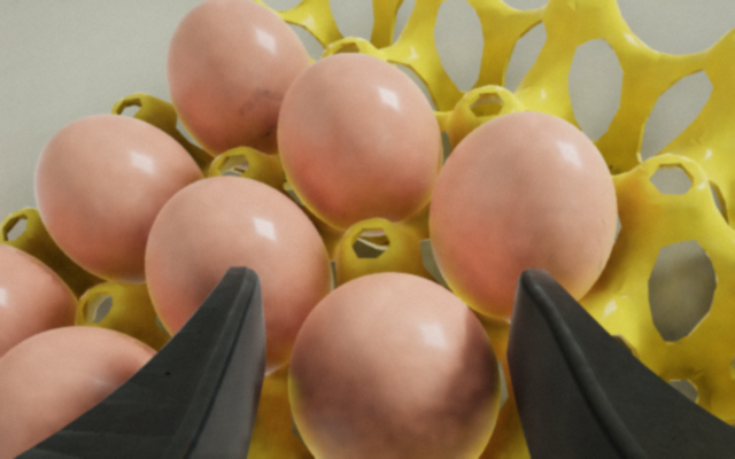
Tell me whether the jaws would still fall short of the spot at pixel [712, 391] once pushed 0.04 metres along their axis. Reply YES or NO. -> NO
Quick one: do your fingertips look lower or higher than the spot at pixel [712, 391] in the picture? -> higher
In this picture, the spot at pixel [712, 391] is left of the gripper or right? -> right
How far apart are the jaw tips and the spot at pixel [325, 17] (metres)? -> approx. 0.143 metres
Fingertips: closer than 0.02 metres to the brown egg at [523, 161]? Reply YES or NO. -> NO
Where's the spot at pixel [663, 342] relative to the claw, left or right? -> right
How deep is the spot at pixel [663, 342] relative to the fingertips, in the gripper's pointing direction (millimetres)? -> approx. 21 millimetres
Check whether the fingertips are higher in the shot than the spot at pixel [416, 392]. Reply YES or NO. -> YES
